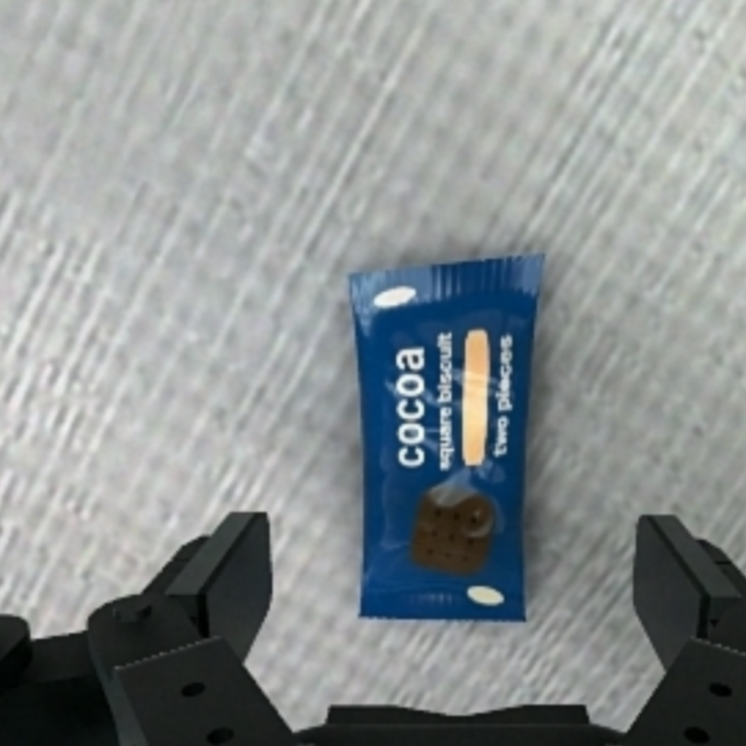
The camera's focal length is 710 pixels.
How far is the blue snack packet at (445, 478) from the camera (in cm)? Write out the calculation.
Physical size ≈ 11.4 cm
Edges: (445, 264), (445, 618)
Size in the image = 618 - 264 = 354 px
Depth = focal length · physical size / size in the image = 710 · 11.4 / 354 = 22.9 cm
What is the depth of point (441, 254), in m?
0.213
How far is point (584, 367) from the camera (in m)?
0.223
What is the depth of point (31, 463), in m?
0.223
